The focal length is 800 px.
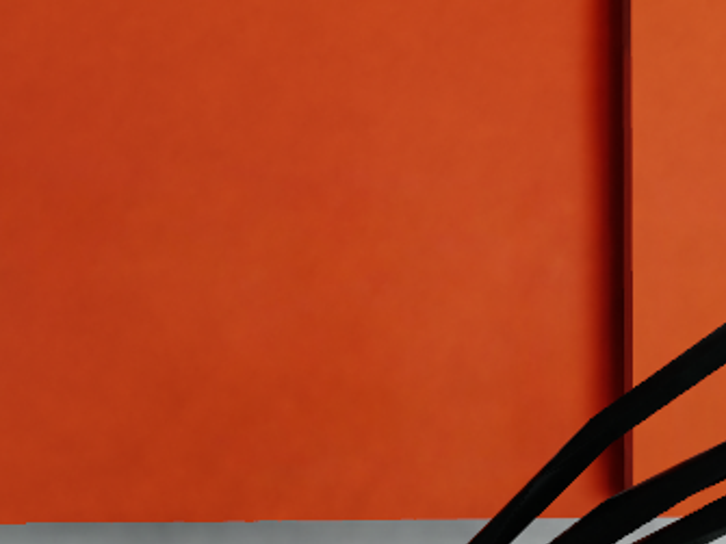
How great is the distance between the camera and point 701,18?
0.122 m

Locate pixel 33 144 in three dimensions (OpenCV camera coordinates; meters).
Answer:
(-0.049, -0.019, 0.140)

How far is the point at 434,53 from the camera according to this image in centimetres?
13.4

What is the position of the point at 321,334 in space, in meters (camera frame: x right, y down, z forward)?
(-0.006, 0.010, 0.129)

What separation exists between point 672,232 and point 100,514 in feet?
0.319

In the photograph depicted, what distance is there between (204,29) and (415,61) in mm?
33

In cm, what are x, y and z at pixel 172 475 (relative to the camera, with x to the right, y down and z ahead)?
(-2.8, 3.2, 12.9)

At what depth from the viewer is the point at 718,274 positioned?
0.378 feet

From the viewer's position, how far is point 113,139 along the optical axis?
5.43 inches

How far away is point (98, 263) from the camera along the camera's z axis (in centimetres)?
13.5

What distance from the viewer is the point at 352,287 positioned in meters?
0.129

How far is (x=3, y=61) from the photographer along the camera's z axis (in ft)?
0.466

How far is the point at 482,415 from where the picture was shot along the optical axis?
12.3 cm

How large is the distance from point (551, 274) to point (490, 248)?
1.1cm

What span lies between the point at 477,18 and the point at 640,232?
4.4 cm

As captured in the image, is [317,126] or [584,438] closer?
[584,438]

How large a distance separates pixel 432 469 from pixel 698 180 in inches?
2.39

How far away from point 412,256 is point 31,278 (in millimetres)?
58

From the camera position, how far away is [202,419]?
129 millimetres
